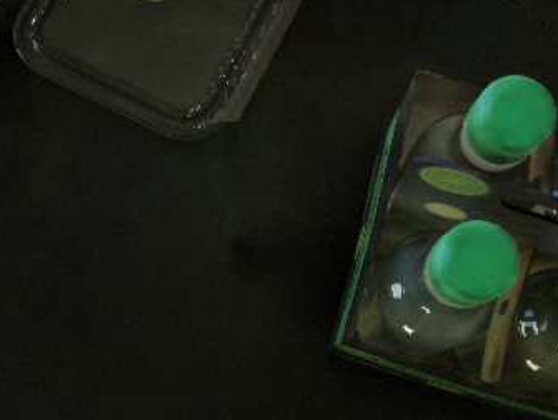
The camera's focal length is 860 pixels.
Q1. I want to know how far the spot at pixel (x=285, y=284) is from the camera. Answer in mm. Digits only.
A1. 437

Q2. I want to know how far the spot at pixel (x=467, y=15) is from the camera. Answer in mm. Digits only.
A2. 472

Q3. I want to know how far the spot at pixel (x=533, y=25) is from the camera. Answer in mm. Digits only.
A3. 472

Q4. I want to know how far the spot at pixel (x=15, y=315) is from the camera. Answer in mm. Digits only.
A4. 431

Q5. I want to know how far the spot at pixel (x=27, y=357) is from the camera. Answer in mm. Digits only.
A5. 426

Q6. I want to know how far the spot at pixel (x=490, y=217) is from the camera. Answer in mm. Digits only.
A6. 315

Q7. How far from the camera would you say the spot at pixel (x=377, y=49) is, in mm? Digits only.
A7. 467

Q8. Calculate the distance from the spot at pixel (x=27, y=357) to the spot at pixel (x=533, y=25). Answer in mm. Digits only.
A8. 319

